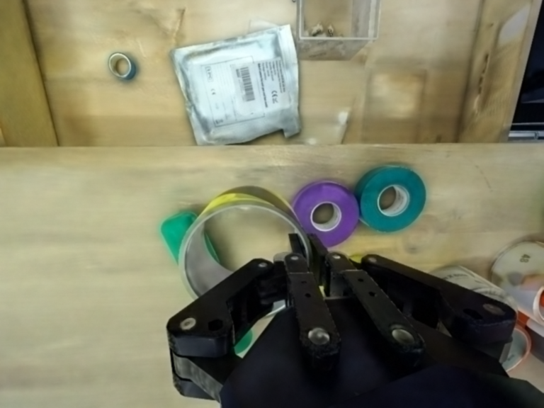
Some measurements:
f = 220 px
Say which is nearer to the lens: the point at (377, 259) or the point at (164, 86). The point at (377, 259).
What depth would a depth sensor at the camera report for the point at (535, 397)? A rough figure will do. 4 centimeters.
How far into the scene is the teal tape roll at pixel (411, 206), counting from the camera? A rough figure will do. 24 centimeters.
